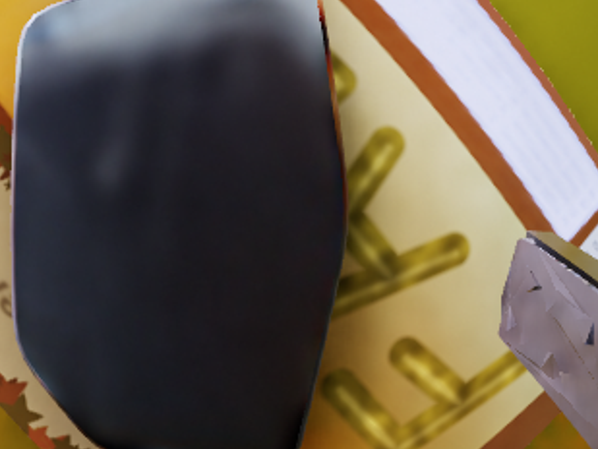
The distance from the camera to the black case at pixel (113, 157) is 4.1 inches.
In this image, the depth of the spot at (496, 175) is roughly 5.4 inches.
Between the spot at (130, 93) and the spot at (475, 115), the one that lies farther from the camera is the spot at (475, 115).
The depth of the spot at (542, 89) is 5.4 inches.
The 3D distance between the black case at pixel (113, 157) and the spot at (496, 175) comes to 3.6 inches.
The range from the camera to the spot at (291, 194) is 4.3 inches.
